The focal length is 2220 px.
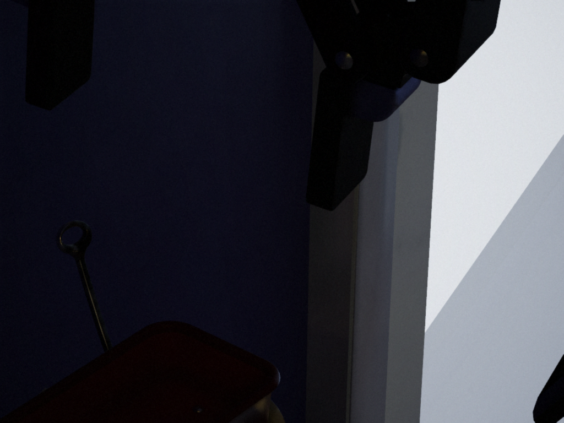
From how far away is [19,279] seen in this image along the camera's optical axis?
77.5cm

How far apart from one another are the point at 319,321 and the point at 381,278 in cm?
4.1

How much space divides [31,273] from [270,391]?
0.166m

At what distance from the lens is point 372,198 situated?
1.047m

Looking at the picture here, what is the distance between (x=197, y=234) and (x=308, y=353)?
0.180m

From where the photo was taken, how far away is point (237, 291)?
97.5cm

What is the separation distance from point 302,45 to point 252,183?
0.068 meters

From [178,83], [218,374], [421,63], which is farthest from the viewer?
[178,83]

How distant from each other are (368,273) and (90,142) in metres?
0.289

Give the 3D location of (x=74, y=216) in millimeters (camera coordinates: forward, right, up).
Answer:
(806, -75, -2)

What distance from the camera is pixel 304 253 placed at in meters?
1.048

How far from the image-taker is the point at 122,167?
83.6 centimetres

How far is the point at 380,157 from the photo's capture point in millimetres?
1044

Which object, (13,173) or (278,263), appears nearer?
(13,173)

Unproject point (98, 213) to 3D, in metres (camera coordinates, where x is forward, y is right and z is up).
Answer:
(0.825, -0.068, -0.001)

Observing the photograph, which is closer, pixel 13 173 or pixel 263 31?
pixel 13 173

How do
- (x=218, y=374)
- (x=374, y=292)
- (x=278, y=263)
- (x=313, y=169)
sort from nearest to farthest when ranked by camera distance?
1. (x=313, y=169)
2. (x=218, y=374)
3. (x=278, y=263)
4. (x=374, y=292)

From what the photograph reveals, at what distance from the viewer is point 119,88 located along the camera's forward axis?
818 millimetres

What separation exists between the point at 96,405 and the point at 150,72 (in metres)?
0.213

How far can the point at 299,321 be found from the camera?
3.484ft

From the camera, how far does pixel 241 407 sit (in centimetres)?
63.6

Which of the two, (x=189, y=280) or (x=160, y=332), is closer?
(x=160, y=332)

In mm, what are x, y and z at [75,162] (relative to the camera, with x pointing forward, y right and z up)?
(797, -74, 18)
